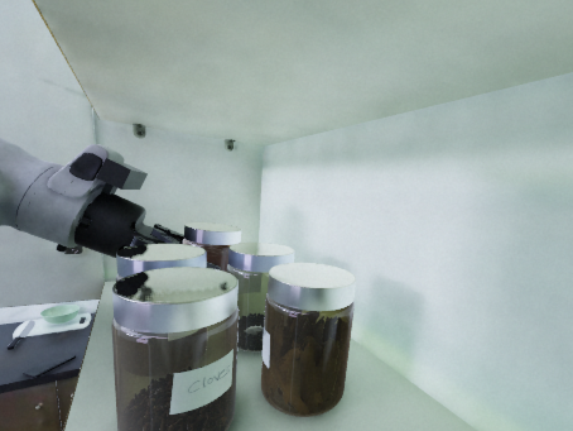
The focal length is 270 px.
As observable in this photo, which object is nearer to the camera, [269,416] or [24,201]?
[269,416]

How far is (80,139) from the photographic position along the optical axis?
0.483 meters

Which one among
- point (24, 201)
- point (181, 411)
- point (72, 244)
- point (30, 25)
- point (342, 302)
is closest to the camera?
point (181, 411)

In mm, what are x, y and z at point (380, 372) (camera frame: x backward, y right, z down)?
(-262, 105, 174)

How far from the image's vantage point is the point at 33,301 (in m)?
0.474

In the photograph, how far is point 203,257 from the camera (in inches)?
11.09

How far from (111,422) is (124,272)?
0.385 feet

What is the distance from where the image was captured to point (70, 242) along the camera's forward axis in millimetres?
350

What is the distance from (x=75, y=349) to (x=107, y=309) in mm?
1294

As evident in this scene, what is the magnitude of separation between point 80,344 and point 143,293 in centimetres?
162.3

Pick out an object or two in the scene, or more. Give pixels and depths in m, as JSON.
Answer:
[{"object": "cinnamon jar", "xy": [311, 387], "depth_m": 0.198}, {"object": "white board", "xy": [39, 326], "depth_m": 1.529}, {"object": "thin black bar", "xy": [34, 372], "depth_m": 1.157}]

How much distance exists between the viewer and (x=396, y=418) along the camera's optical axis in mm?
200

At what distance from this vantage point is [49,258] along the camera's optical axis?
1.569 feet

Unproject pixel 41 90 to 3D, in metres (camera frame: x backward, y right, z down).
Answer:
(-0.465, -0.341, -0.168)

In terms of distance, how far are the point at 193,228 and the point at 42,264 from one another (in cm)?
28.7

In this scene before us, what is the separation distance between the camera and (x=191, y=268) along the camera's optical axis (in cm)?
23.0

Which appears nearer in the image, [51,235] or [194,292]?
[194,292]

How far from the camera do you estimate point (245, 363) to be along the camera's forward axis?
0.911ft
